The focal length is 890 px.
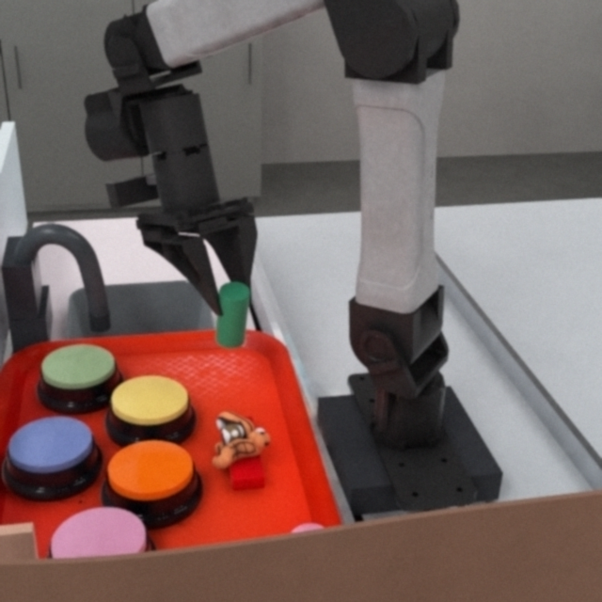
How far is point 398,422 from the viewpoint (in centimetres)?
80.7

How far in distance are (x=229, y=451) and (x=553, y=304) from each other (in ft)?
1.80

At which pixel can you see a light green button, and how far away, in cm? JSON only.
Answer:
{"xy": [69, 373], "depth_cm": 86.7}

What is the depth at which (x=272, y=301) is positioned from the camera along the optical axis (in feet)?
3.65

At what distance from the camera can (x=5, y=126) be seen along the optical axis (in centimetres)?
122.8

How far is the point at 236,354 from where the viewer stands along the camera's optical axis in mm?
975

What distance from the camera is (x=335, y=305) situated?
113.1 centimetres

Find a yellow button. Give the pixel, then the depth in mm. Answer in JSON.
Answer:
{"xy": [173, 409], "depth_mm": 823}

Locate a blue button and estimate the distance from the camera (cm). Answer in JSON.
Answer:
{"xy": [66, 469], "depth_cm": 75.5}

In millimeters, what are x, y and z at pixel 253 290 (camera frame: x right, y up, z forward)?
(-60, 14, 1132)

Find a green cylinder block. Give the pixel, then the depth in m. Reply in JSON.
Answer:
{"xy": [230, 292], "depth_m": 0.832}

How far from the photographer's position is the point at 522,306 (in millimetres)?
1144

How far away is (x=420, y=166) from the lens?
0.71 meters

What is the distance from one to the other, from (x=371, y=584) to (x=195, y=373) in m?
0.44

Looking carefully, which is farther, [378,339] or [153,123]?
[153,123]

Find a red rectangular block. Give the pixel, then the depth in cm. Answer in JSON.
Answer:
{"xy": [247, 467], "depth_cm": 78.6}

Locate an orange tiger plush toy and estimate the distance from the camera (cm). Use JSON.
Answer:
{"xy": [245, 433], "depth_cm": 80.8}

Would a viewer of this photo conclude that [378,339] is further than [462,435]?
No

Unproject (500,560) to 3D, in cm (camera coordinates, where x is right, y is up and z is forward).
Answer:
(12.5, -16.2, 55.7)

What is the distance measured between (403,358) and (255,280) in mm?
389

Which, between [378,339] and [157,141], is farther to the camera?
[157,141]

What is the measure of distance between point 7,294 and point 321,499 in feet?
1.43

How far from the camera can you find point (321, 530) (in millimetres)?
511
